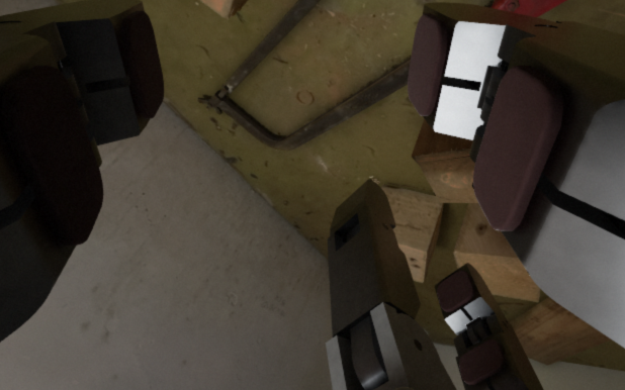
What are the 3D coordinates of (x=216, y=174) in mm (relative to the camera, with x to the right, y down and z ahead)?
(-152, -33, 584)

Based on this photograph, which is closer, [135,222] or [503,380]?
[503,380]

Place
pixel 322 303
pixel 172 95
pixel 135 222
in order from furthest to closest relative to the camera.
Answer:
pixel 322 303, pixel 172 95, pixel 135 222

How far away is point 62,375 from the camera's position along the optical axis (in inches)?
16.31

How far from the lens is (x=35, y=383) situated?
1.306 ft

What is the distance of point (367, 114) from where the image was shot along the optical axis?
0.400 meters

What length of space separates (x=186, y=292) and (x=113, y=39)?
478mm

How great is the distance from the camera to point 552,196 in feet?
0.200

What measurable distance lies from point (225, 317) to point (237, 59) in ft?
1.210

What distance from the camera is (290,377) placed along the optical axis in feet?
2.010

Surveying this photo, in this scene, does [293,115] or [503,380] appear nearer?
[503,380]

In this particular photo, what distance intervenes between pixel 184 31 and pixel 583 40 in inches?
17.00

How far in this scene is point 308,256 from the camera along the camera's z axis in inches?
26.83

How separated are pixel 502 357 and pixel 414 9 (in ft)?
0.855

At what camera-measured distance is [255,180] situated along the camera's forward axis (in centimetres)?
60.3

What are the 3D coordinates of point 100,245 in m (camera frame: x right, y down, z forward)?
(-0.266, 0.063, 0.461)

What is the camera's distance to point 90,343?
17.20 inches

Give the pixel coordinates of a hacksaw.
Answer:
(308, 132)
